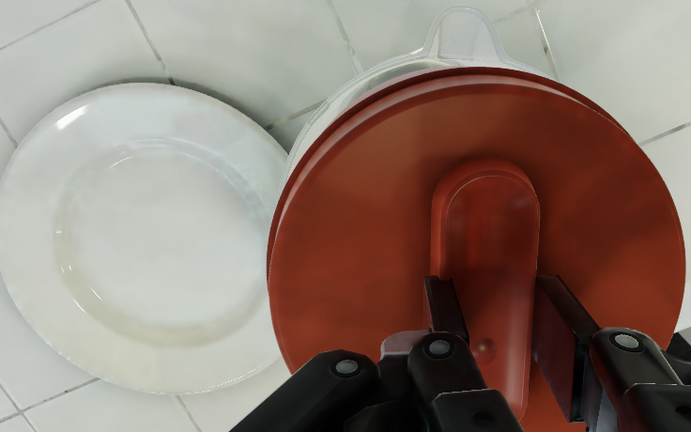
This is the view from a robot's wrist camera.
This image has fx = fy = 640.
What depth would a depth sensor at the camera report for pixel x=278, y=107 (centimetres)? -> Approximately 41.4 centimetres
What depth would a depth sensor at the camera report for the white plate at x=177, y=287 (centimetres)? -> Approximately 44.4 centimetres
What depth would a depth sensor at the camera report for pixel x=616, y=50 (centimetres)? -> Approximately 39.2 centimetres
